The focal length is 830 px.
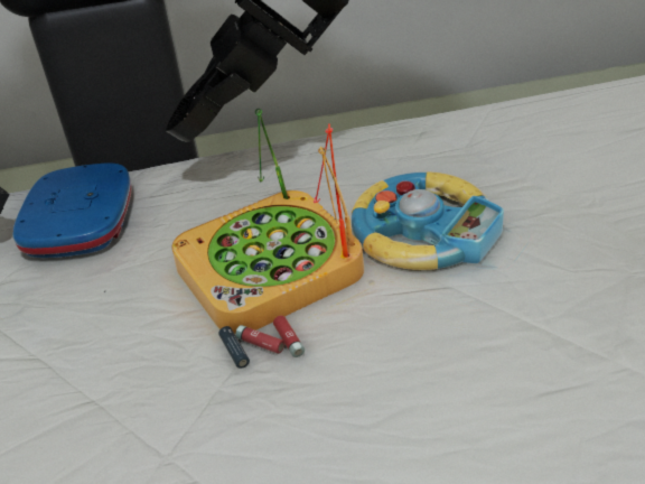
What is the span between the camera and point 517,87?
2351 mm

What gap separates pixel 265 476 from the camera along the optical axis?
2.288 feet

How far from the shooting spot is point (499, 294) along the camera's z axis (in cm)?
84.4

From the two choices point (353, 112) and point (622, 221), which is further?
point (353, 112)

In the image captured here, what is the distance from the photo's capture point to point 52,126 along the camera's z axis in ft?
7.046

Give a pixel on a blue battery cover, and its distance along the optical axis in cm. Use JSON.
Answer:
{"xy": [80, 194], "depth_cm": 100.7}

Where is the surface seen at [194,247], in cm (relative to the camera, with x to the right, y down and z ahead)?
(-13.9, 0.5, 90.1)

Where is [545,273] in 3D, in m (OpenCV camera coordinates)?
(0.233, 0.033, 0.862)

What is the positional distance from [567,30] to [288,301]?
1732 mm

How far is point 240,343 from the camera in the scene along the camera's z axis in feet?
2.654

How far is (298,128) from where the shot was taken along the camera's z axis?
7.504 ft

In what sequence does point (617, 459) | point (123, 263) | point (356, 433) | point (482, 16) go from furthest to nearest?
point (482, 16) > point (123, 263) > point (356, 433) > point (617, 459)

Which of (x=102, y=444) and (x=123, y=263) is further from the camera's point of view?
(x=123, y=263)

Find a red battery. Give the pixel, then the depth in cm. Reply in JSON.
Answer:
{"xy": [289, 334], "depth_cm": 80.5}

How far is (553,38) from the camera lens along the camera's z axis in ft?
7.506

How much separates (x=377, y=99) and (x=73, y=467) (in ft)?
5.633

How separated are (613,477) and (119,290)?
531 millimetres

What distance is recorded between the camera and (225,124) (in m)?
2.246

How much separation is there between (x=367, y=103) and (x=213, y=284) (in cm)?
152.4
